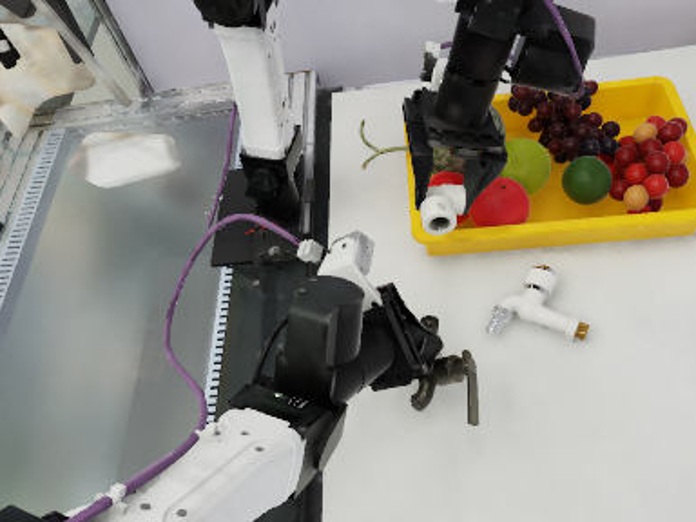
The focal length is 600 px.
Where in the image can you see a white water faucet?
[539,274]

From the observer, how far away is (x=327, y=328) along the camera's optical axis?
0.461m

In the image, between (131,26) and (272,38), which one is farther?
(131,26)

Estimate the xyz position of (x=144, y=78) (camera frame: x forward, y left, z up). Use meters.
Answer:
(1.067, 0.363, 0.324)

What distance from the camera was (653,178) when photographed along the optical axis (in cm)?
71.7

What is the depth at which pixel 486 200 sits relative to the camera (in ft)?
2.444

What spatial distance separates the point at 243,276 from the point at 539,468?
452 mm

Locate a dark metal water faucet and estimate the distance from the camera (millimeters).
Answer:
(441, 376), 624 millimeters

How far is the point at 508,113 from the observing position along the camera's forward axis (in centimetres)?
88.2

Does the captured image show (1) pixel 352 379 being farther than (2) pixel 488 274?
No

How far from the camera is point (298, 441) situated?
16.42 inches

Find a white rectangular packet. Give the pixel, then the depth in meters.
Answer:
[120,149], 1.012 meters

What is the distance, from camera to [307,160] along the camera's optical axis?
951mm

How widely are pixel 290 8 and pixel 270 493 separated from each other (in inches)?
31.60

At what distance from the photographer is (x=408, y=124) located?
2.118 ft

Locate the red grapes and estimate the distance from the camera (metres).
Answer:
(637,149), 0.771 metres

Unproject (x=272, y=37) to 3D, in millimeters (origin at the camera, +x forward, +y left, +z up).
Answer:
(626, 79, 233)

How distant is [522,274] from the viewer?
0.775 metres

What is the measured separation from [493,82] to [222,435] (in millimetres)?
413

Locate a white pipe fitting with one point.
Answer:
[434,214]

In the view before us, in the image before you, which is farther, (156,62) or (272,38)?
(156,62)

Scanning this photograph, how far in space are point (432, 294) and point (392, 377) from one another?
0.686 ft
